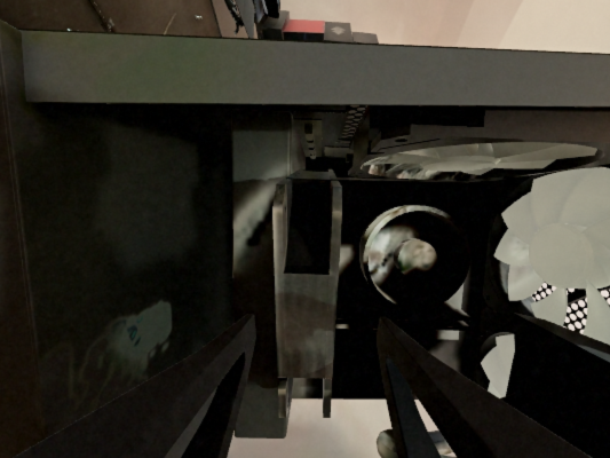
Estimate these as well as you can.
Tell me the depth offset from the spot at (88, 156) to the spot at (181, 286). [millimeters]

~66 mm

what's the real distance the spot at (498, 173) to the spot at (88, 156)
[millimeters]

~237 mm

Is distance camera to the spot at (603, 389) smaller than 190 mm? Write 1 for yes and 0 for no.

1

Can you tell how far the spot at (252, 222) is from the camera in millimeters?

~131 mm

